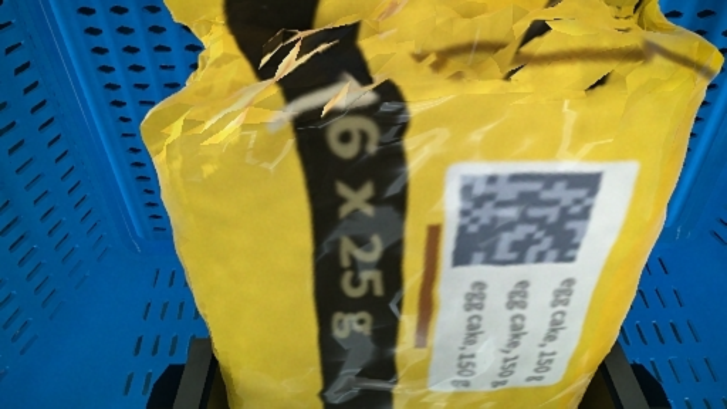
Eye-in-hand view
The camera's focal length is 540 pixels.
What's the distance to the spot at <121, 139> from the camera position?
Measured from the camera, the spot at <121, 139> is 23.0 centimetres away.
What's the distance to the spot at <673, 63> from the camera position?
Measured from the camera, the spot at <673, 63> is 7.5 centimetres away.
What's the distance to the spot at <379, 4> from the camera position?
Measured from the camera, the spot at <379, 4> is 8.8 centimetres away.
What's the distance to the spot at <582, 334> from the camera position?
Measured from the camera, the spot at <582, 334> is 10.1 centimetres away.
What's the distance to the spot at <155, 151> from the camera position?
Measured from the camera, the spot at <155, 151> is 8.4 centimetres away.
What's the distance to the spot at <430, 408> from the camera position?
Measured from the camera, the spot at <430, 408> is 11.4 centimetres away.
